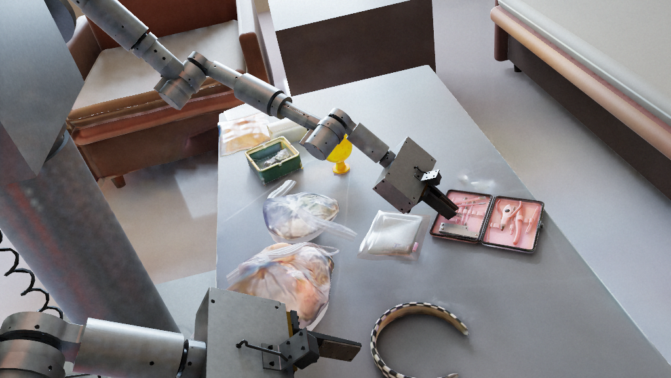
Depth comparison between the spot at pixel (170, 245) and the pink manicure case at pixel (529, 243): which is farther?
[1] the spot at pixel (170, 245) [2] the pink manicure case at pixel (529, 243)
[1] the spot at pixel (170, 245)
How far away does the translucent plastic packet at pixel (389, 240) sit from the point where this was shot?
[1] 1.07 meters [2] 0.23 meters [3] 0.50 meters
[1] 1.07 meters
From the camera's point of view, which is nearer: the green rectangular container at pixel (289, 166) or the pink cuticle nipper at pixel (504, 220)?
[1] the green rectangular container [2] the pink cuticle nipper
[2] the pink cuticle nipper
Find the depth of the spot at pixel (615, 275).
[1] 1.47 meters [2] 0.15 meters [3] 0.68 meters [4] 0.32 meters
[1] 1.47 meters
